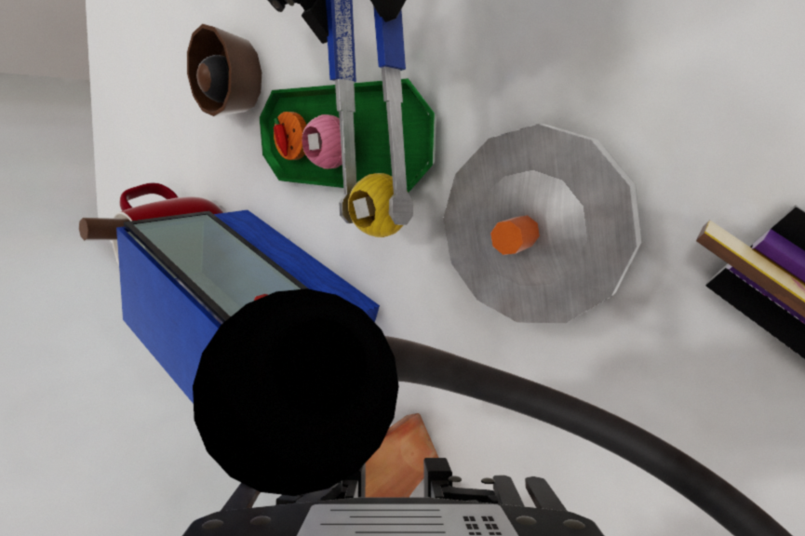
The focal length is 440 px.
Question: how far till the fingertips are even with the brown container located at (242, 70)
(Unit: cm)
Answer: The brown container located at (242, 70) is 15.7 cm ahead.

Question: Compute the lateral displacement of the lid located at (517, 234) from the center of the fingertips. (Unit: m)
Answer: Roughly 0.058 m to the right for the lid located at (517, 234).

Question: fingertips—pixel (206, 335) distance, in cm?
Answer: The gap is 18.1 cm.

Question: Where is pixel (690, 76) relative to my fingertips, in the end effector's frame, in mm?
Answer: The hand-frame displacement from the fingertips to pixel (690, 76) is 127 mm to the right, 165 mm up and 10 mm forward.

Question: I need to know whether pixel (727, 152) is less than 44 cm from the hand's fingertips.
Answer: yes

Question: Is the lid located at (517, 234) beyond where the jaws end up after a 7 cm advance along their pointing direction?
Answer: no

